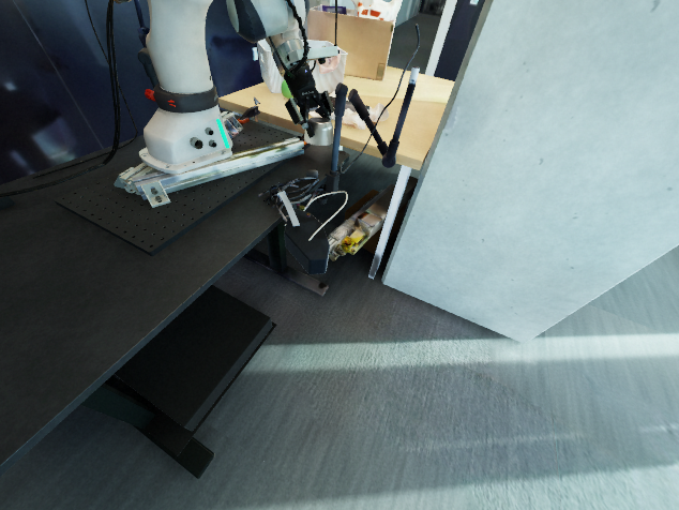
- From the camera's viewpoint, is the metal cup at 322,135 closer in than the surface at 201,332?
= Yes
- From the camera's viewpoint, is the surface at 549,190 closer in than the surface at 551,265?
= Yes
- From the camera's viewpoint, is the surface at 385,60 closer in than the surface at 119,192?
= No
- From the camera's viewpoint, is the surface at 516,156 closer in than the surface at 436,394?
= Yes
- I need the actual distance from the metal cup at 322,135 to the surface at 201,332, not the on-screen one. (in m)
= 0.884
